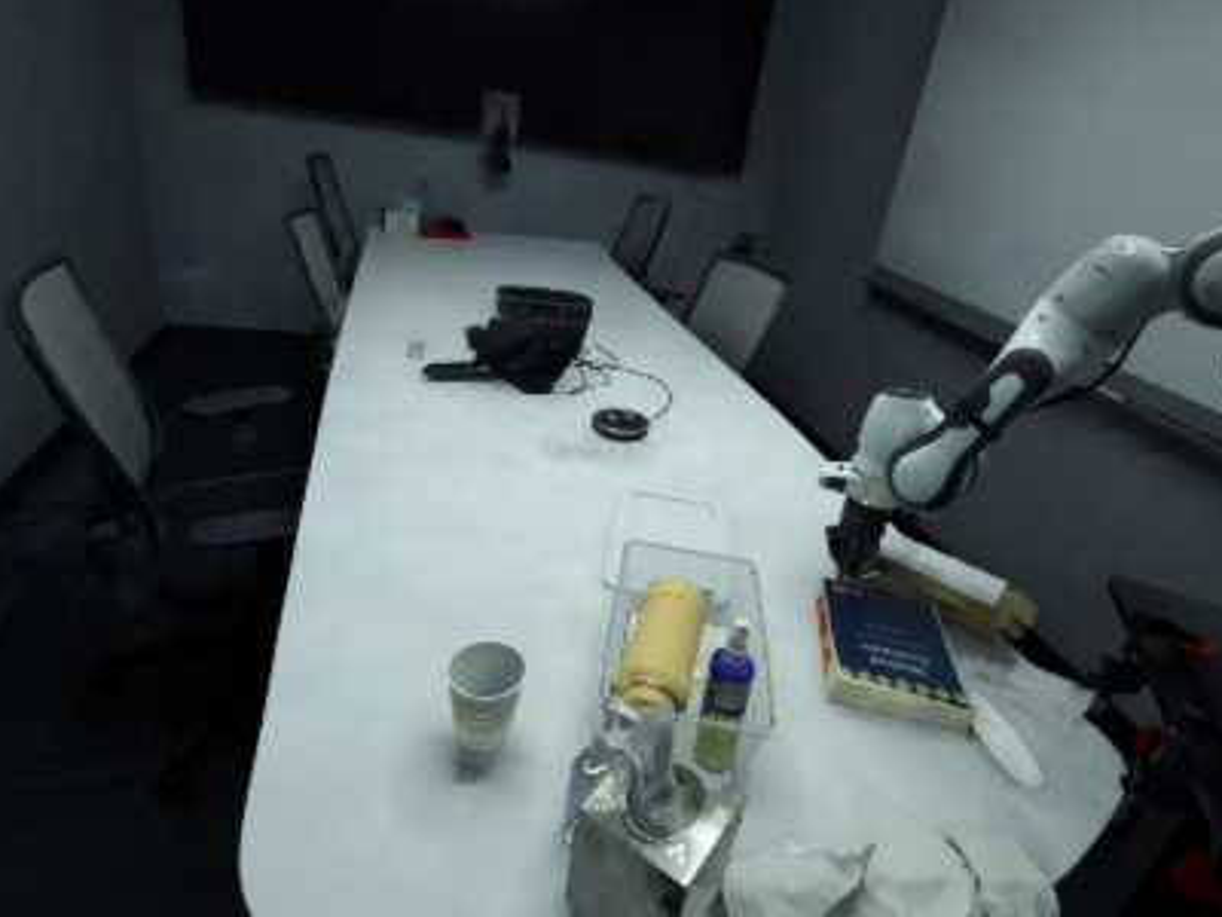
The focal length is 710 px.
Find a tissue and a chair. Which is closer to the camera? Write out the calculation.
Tissue: at (655, 753), depth ≈ 62.8 cm
Chair: at (71, 349), depth ≈ 134.3 cm
Comparison: 62.8 < 134.3
Answer: tissue
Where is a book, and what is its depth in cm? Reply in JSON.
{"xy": [893, 670], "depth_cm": 97.4}
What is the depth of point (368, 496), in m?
1.248
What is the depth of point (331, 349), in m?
2.035
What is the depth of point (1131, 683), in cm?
98.6
